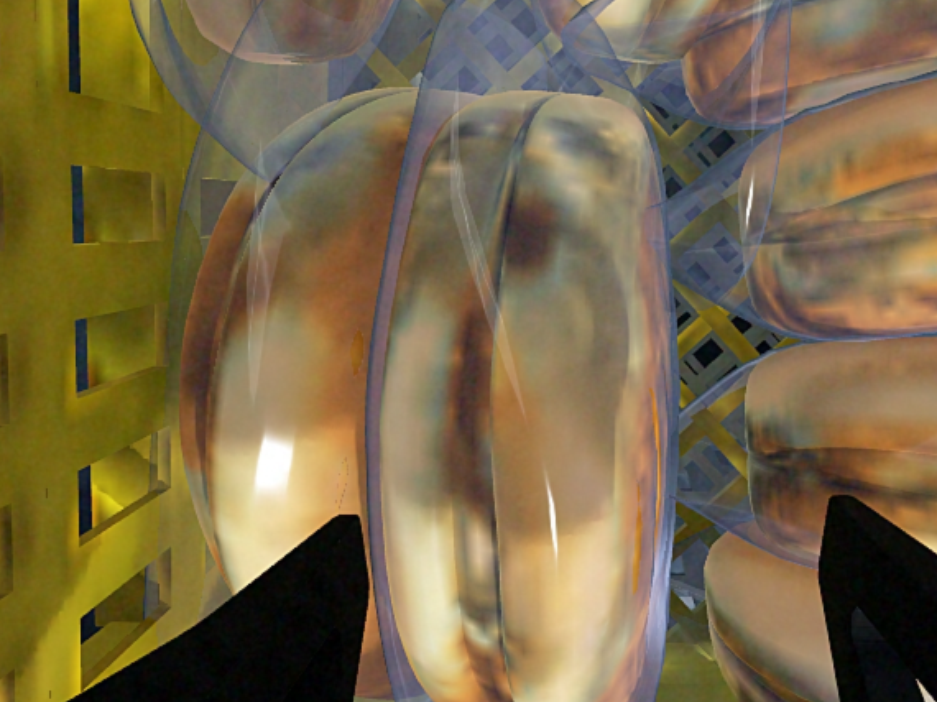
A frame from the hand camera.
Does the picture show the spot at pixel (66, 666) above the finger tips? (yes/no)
no

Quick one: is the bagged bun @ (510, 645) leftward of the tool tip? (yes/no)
yes

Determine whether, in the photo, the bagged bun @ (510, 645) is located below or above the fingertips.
below

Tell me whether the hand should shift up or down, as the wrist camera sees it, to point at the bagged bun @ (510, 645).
down

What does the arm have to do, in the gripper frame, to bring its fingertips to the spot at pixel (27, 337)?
left by 8.3 centimeters; up by 1.8 centimeters; forward by 2.3 centimeters

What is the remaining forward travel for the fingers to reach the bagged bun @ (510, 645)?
~1.7 centimeters

